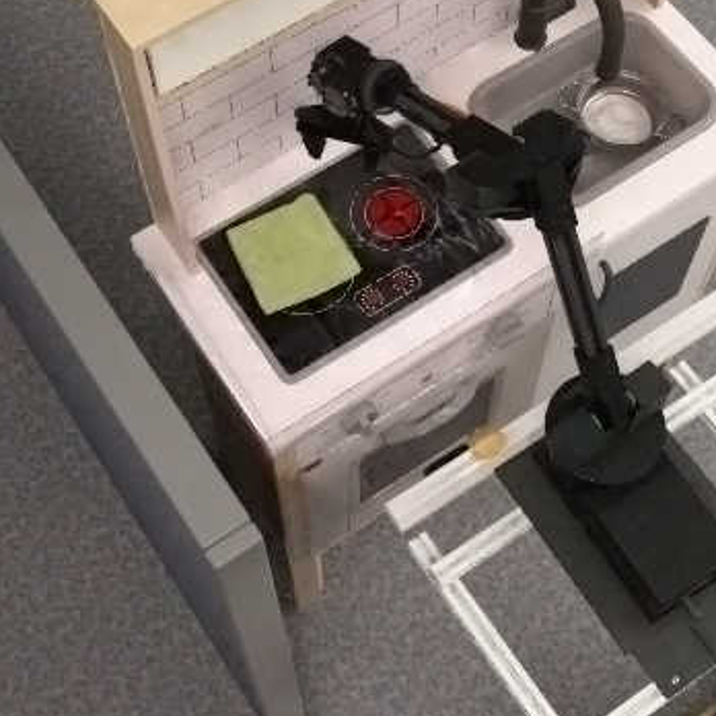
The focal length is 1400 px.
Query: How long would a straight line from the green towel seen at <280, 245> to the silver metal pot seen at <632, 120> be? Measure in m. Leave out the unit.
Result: 0.44
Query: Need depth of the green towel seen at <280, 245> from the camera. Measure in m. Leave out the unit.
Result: 1.43
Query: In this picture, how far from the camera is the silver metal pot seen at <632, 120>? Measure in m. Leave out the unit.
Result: 1.57
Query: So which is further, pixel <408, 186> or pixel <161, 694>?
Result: pixel <161, 694>
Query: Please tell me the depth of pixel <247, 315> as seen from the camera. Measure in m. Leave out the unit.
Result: 1.40
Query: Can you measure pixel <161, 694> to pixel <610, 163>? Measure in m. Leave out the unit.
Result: 0.92
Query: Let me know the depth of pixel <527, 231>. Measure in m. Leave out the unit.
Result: 1.44
